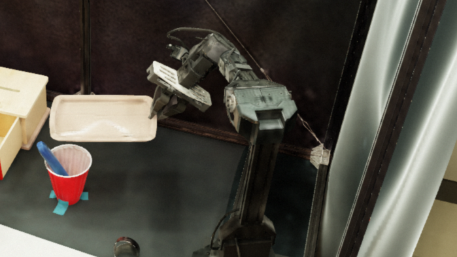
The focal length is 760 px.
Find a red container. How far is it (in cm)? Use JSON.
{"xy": [64, 193], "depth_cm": 161.8}
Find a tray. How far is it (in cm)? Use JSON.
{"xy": [80, 116], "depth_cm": 161.4}
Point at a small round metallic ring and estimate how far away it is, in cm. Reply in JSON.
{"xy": [126, 246], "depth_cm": 155.8}
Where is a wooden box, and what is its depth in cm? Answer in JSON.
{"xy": [23, 95], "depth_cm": 175.4}
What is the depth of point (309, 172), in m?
1.783
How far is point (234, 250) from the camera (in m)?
1.394
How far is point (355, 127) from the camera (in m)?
1.387
